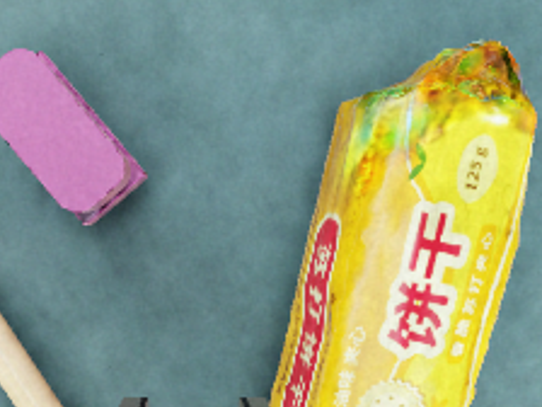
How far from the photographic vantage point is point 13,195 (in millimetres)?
228

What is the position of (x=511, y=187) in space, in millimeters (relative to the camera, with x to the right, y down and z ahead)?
(75, -4, 201)

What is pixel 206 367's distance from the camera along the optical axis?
24.1cm

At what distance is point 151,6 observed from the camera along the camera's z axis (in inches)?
9.37

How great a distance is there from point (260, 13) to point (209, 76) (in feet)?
0.108

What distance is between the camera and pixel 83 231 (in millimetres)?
233

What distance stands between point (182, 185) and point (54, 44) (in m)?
0.078

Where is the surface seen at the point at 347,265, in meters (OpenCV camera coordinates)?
(0.024, 0.021, 0.194)

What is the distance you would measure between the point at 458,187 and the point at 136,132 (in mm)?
124

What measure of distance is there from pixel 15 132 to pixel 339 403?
5.65 inches

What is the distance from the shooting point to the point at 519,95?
206mm

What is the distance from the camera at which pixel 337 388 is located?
19.2 cm

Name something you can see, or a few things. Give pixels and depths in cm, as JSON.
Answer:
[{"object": "purple toy block", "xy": [78, 139], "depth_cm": 19.4}, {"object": "yellow biscuit pack", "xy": [451, 185], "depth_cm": 19.7}]

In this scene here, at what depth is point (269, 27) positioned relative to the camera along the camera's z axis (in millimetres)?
246

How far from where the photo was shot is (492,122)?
0.653ft
